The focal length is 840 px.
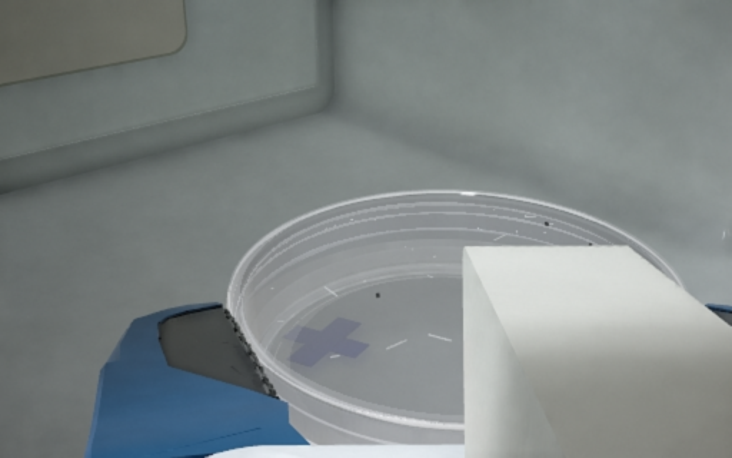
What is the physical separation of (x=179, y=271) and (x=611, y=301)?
223 millimetres

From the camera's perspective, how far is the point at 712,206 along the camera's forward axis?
264 mm

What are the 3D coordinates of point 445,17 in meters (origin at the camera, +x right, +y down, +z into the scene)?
(0.031, -0.083, 0.332)

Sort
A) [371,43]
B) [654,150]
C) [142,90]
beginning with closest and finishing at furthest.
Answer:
[654,150], [142,90], [371,43]

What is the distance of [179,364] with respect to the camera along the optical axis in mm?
118

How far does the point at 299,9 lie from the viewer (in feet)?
1.191

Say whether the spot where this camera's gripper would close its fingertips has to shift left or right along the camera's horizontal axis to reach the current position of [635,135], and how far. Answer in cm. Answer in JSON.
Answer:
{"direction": "right", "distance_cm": 7.3}

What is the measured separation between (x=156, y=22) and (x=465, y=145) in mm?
130

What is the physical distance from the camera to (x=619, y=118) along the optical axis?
0.283 m

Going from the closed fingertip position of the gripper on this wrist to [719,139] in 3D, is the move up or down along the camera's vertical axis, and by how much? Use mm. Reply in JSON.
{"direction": "up", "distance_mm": 50}

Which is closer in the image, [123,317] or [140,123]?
[123,317]

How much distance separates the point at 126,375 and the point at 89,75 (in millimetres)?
228

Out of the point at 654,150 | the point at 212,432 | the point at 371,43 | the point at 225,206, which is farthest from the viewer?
the point at 371,43

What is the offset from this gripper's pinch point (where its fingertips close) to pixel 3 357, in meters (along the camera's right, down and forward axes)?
(-0.111, 0.011, 0.055)

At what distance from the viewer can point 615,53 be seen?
279mm

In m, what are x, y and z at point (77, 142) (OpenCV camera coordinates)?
(-0.110, -0.033, 0.321)

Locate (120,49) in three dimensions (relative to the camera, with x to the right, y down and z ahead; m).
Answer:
(-0.093, -0.068, 0.317)

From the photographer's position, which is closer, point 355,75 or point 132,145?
point 132,145

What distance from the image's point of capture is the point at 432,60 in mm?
342

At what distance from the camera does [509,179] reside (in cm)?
31.8

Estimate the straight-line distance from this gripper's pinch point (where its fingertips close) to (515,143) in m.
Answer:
0.174

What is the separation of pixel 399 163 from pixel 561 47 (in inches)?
3.03

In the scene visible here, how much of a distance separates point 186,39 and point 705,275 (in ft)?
0.693

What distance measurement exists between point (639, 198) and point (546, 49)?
0.207 feet

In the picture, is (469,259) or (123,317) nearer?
(469,259)

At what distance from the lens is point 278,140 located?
0.356 m

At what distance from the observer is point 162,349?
12.6 centimetres
